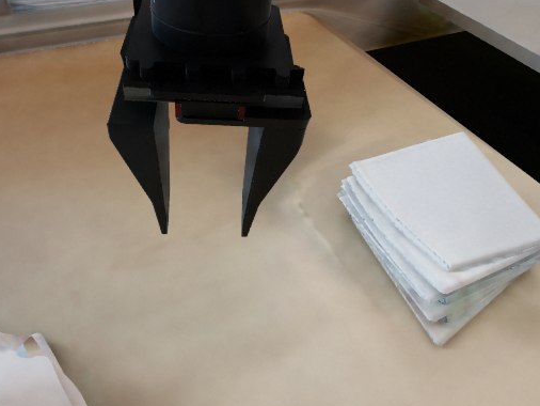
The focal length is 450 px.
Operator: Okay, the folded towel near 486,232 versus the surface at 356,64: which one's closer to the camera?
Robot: The folded towel near 486,232 is closer.
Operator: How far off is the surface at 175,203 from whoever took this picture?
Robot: 53.1 centimeters or so.
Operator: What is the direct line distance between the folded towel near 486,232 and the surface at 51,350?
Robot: Around 41.3 centimeters.
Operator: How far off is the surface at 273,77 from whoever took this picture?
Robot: Around 20.4 centimeters.
